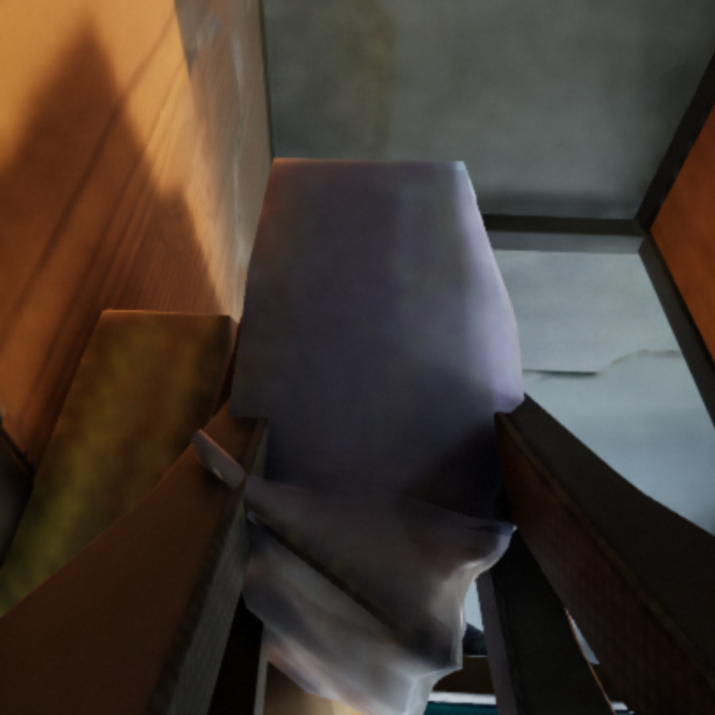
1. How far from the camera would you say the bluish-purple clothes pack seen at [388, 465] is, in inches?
2.9
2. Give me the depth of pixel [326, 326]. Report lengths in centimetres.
8.1
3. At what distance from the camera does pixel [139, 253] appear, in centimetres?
15.8
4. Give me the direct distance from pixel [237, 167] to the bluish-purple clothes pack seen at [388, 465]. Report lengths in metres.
0.249
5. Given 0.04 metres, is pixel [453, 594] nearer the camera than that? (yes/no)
No.
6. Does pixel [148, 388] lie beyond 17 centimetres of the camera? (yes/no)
No.
